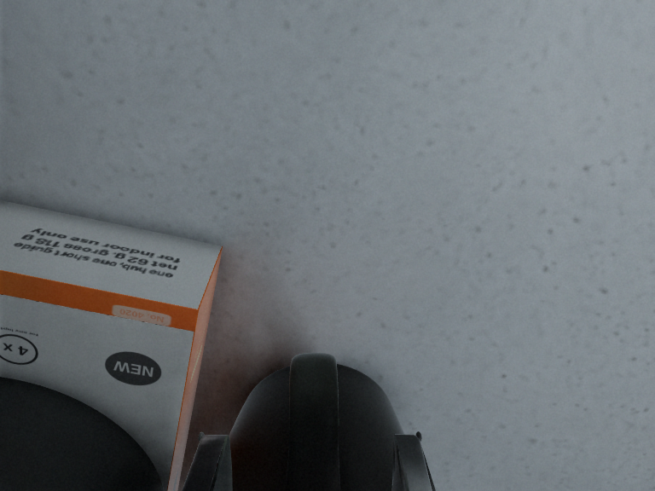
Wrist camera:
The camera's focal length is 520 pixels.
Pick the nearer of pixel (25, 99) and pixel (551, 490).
pixel (25, 99)
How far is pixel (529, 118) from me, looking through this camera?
18.2 cm
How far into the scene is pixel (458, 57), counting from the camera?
17.3 cm
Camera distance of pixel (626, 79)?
17.6 cm
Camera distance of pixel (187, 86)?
17.7 cm
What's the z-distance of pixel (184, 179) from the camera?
19.2 cm
